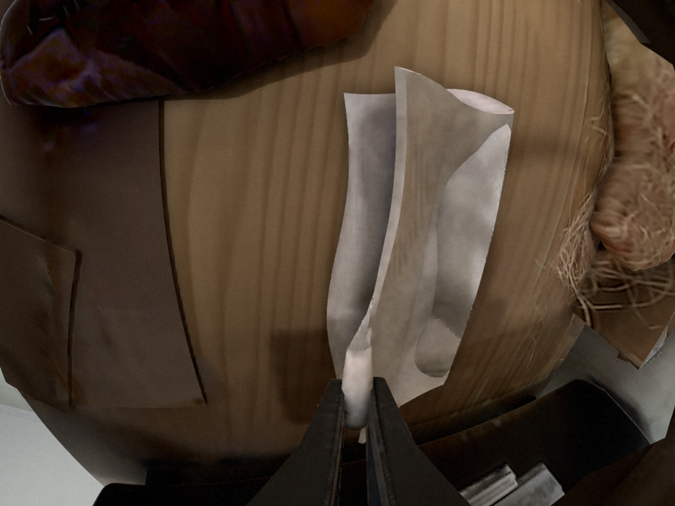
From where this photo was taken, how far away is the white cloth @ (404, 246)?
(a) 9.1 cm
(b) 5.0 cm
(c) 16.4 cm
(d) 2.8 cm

a

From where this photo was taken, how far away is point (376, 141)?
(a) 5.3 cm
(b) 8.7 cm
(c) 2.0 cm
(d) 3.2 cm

b

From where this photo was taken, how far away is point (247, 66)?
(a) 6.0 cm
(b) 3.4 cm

a

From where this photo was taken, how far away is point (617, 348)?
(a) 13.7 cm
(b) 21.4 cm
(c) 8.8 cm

a

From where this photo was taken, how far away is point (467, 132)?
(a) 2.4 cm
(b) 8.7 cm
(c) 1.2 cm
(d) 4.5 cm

b

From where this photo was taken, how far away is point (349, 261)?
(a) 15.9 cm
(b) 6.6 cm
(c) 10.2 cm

c

